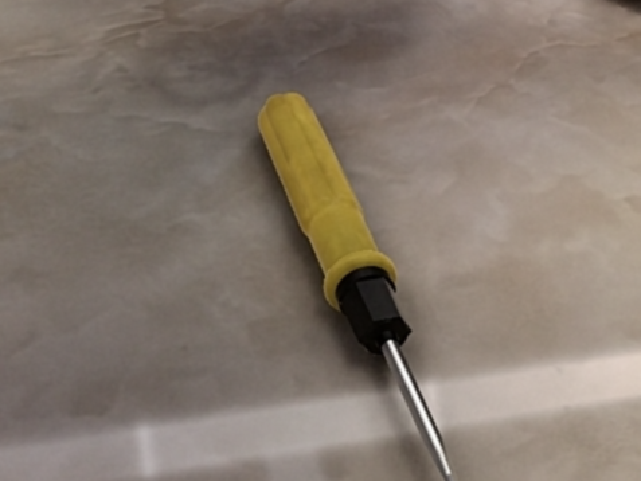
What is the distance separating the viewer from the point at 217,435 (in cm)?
24.1

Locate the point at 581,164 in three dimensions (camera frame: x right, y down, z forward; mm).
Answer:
(78, -23, 323)

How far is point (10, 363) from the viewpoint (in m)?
0.26

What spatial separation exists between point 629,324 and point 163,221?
12.7cm

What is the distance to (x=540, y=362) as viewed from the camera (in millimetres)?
263

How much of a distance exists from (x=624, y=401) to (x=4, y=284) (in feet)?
0.52

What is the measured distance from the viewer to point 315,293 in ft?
0.91

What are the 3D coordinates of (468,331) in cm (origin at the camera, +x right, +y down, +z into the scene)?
(3.7, 2.3, 26.9)

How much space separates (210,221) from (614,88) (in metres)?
0.15

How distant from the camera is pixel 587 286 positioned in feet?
0.93

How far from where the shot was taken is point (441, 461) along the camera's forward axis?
224 millimetres

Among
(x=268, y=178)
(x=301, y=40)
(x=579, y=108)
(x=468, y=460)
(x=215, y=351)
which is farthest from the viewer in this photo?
(x=301, y=40)

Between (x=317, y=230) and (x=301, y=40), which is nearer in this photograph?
(x=317, y=230)

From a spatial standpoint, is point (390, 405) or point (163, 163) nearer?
point (390, 405)

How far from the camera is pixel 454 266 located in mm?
287

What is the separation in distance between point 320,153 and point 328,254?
37 millimetres

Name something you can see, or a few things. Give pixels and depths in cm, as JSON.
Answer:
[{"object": "yellow screwdriver", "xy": [321, 219], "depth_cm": 27.6}]

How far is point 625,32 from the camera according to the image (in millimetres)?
381
